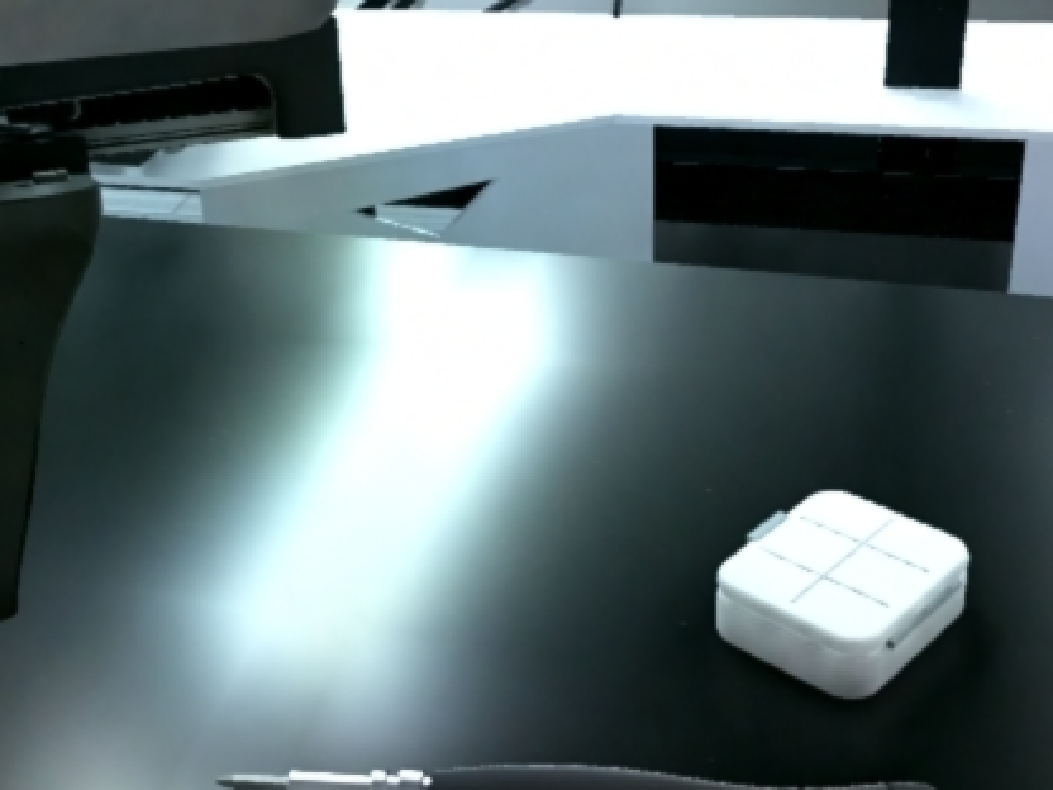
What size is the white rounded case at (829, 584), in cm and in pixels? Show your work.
True size ≈ 4.9 cm
Edge pixels: (746, 543), (936, 637)
Size in pixels = √((936 - 746)² + (637 - 543)²) = 212 px
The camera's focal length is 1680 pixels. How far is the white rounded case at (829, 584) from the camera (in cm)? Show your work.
Depth = focal length · true size / size in pixels = 1680 · 4.9 / 212 = 38.8 cm
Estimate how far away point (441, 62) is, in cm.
76.2
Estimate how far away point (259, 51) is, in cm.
26.2
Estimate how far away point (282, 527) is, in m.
0.470
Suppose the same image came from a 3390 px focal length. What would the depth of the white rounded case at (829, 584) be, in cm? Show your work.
Depth = focal length · true size / size in pixels = 3390 · 4.9 / 212 = 78.4 cm
